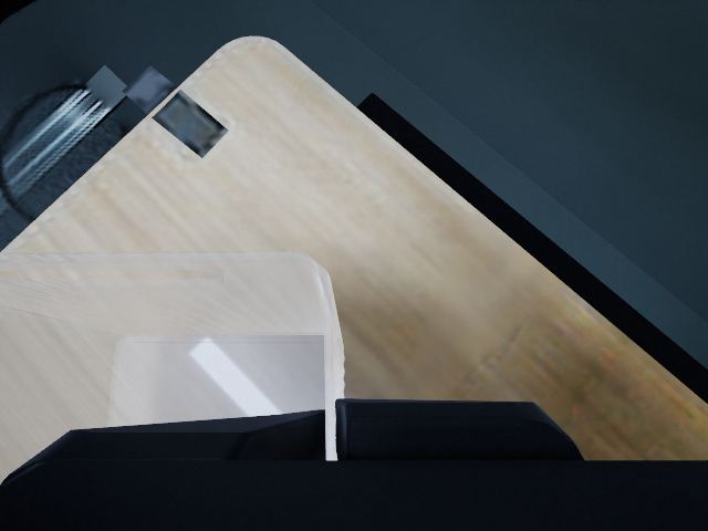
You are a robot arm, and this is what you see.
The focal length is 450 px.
point (695, 236) further than 23 inches from cam
True or false?
True
Out of point (477, 90) and point (530, 246), which one is the farther away?
Point (477, 90)
Give me the range from the camera to point (654, 86). Measure in inches.
34.1 inches
What's the depth to point (429, 34) (inches)?
36.2 inches
Report the depth value at point (698, 12). Measure in inches.
35.0 inches
